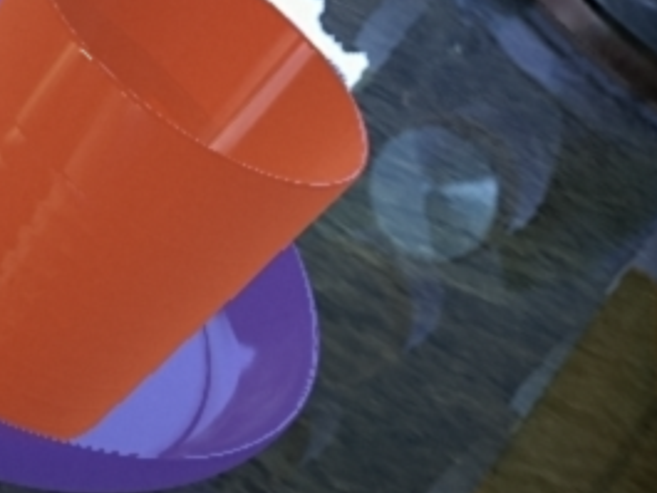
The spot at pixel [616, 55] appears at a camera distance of 95 cm.
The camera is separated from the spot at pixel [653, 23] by 96 cm.
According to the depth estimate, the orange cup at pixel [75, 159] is 56 cm from the camera.
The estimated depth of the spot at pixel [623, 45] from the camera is 95 cm.
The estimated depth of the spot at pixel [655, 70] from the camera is 95 cm.
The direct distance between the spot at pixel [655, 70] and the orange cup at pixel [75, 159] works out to 42 cm.
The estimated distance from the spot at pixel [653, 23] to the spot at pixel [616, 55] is 2 cm.
